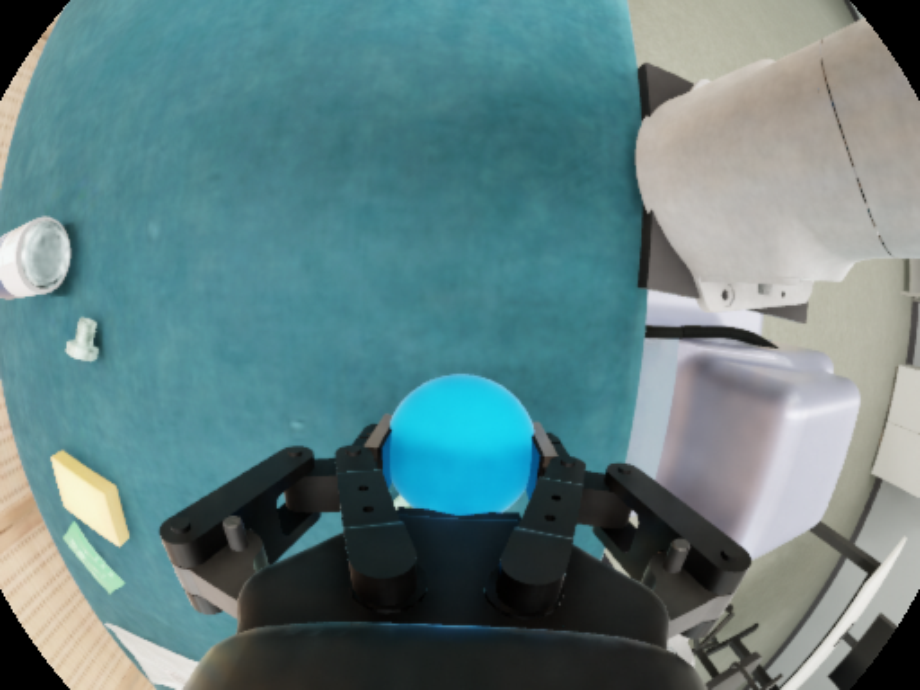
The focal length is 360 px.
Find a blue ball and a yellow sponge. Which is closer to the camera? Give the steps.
Blue ball: at (469, 448), depth ≈ 11.5 cm
Yellow sponge: at (99, 504), depth ≈ 18.6 cm
Comparison: 11.5 < 18.6
Closer to the camera: blue ball
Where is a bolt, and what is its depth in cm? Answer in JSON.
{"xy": [79, 349], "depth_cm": 16.3}
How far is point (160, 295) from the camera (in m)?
0.188
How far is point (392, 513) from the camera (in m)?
0.071
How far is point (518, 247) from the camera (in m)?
0.204
